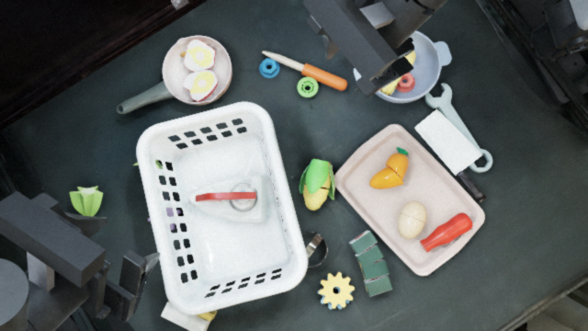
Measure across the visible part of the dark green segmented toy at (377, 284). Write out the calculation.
Real size ≈ 3.9 cm
Edges: (366, 288), (390, 280)
Size in pixels = √((390 − 366)² + (288 − 280)²) = 25 px
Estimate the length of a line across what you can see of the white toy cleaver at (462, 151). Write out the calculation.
Real size ≈ 5.1 cm
Edges: (447, 165), (472, 144)
Size in pixels = √((472 − 447)² + (165 − 144)²) = 33 px
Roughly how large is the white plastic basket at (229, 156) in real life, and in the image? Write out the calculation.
Real size ≈ 27.3 cm
Edges: (194, 114), (243, 302)
Size in pixels = √((243 − 194)² + (302 − 114)²) = 194 px
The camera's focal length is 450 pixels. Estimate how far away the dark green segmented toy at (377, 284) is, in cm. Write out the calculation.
Distance from the camera = focal length × real size / size in pixels = 450 × 3.9 / 25 = 70.2 cm
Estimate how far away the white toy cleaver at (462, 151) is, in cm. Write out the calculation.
Distance from the camera = focal length × real size / size in pixels = 450 × 5.1 / 33 = 69.5 cm
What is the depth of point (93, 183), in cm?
76.6
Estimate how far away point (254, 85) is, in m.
0.777
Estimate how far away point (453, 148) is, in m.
0.738
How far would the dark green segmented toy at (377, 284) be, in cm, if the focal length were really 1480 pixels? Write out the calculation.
Distance from the camera = focal length × real size / size in pixels = 1480 × 3.9 / 25 = 230.9 cm
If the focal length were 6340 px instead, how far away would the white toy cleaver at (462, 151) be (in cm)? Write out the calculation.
Distance from the camera = focal length × real size / size in pixels = 6340 × 5.1 / 33 = 979.8 cm
